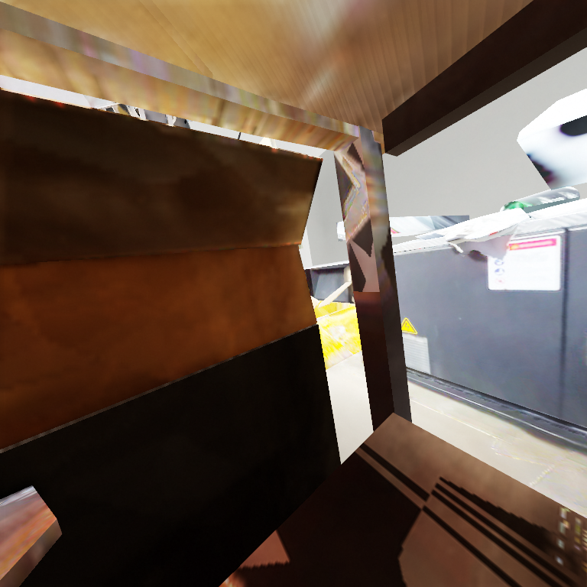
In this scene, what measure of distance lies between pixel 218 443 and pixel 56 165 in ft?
0.898

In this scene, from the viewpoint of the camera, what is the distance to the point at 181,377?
0.202m

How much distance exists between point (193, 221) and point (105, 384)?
163 mm

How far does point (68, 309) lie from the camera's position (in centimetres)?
15.5

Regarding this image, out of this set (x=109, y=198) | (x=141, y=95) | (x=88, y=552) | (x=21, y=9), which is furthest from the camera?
(x=88, y=552)

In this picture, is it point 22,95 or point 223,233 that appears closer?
point 22,95

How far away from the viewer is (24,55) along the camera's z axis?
86mm

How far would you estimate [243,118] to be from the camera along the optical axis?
0.143 m

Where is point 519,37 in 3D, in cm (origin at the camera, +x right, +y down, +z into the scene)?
(13.6, -15.4, 11.5)

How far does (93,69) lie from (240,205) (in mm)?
108

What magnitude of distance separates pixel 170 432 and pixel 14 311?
15.9cm

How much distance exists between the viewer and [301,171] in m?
0.198

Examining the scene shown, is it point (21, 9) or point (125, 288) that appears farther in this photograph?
point (125, 288)

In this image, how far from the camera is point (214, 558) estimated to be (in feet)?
0.719

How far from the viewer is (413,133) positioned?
168 mm

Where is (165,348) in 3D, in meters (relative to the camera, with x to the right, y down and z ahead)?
(-0.128, 0.055, 0.191)

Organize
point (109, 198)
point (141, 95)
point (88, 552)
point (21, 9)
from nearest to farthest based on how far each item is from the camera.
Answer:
point (21, 9) < point (141, 95) < point (109, 198) < point (88, 552)

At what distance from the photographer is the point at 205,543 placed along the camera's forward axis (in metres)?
0.214

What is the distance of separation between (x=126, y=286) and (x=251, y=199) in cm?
14.2

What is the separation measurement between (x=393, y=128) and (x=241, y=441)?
37.4 cm

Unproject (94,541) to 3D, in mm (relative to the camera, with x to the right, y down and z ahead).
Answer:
(-171, 213, 164)

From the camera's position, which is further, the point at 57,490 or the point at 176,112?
the point at 57,490

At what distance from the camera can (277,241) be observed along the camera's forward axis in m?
0.252
